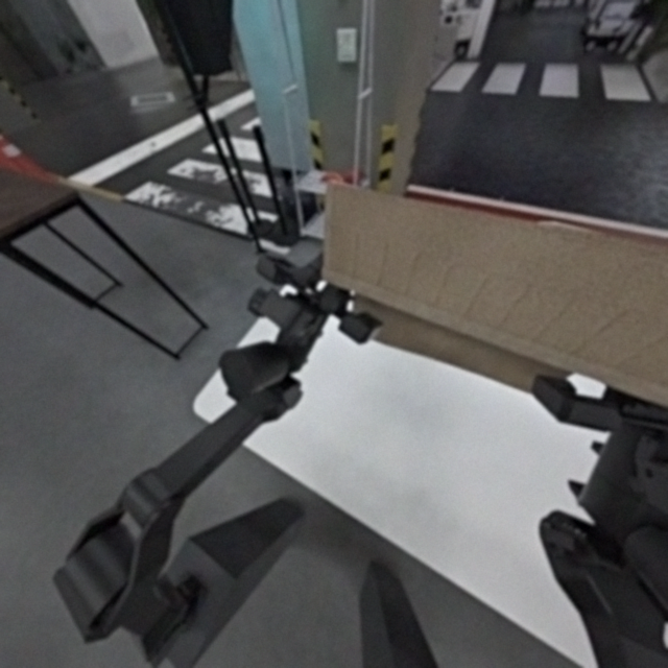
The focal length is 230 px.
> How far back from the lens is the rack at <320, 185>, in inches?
Around 74 in
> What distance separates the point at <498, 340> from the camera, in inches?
Around 8 in
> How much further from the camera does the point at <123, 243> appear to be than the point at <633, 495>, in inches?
Around 36 in
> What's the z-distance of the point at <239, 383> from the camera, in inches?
Around 10 in
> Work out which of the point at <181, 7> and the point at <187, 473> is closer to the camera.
The point at <187, 473>
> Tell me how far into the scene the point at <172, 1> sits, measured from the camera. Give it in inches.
Around 42 in
